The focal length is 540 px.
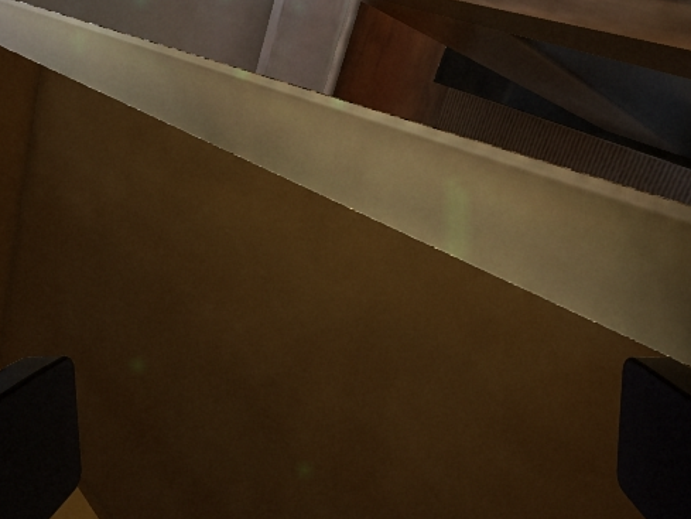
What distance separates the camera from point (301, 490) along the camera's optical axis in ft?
1.165

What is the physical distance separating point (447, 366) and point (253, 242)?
6.55 inches

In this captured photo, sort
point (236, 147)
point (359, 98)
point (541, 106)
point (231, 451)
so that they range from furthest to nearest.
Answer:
point (359, 98) → point (541, 106) → point (231, 451) → point (236, 147)

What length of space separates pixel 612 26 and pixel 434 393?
9.34 inches

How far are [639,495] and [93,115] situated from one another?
22.07 inches

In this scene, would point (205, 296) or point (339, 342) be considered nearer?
point (339, 342)

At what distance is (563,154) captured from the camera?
2.505 ft

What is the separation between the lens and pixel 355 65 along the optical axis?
1.006 m

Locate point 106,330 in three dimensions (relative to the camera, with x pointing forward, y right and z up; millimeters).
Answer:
(518, -227, -67)

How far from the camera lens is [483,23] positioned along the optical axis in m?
0.156

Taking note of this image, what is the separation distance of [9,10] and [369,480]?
0.288 meters

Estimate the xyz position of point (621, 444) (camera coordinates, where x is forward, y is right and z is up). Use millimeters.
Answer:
(84, 43, -29)

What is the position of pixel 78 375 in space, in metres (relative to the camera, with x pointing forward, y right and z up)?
(0.558, -0.272, -0.118)

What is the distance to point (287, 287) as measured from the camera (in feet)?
1.177

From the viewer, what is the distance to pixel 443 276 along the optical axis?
0.284m

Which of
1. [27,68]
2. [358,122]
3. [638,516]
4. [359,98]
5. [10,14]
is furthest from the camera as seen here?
[359,98]

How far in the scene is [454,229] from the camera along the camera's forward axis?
87 mm

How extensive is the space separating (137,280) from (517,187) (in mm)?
454

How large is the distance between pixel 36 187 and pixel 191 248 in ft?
1.015

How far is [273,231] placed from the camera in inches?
14.42

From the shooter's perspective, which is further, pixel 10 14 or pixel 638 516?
pixel 638 516

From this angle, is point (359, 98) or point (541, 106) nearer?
point (541, 106)

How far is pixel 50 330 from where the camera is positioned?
0.601 m
